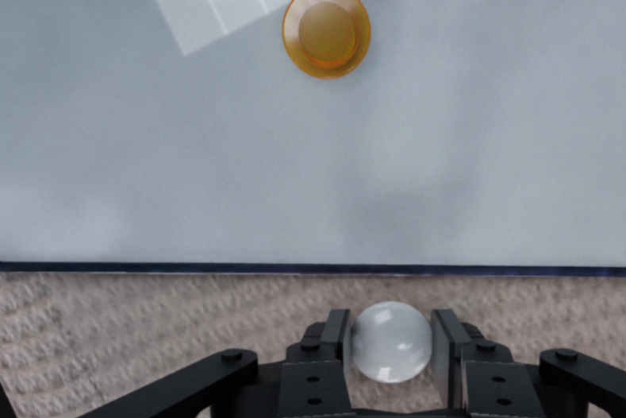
1. How distant is the orange token seen at (333, 46) from the gripper fingertips? Measure in inches.
4.0 in
